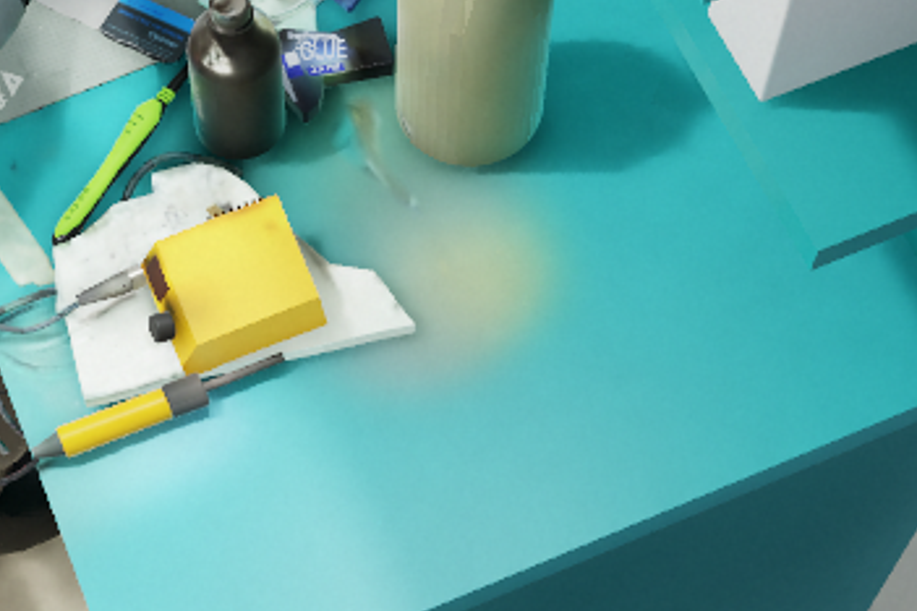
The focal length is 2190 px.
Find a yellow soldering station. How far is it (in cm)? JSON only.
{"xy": [197, 285], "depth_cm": 131.3}
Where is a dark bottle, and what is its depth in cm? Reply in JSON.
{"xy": [215, 61], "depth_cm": 131.8}
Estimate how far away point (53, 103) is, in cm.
142.6
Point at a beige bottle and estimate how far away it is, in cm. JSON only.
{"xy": [461, 97], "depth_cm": 132.9}
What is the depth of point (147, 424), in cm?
131.8
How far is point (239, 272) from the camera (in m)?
1.32
